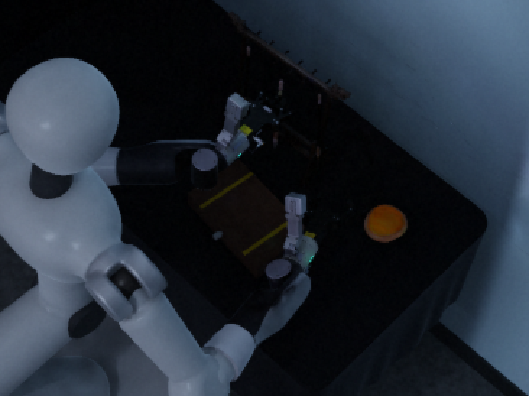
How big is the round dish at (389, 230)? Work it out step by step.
Actual size ≈ 9.4 cm
Opposite edges: (371, 209), (398, 236)
Size in pixels = sqrt((398 - 371)^2 + (236 - 209)^2) = 38 px
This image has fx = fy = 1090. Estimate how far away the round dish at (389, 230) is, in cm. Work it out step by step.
Distance from the camera = focal length * actual size / size in pixels = 1090 * 9.4 / 38 = 269.6 cm
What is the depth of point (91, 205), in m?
2.02
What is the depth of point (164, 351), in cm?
205.7
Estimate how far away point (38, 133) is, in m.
1.81
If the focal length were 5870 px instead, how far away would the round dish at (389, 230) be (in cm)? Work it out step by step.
Distance from the camera = focal length * actual size / size in pixels = 5870 * 9.4 / 38 = 1452.1 cm
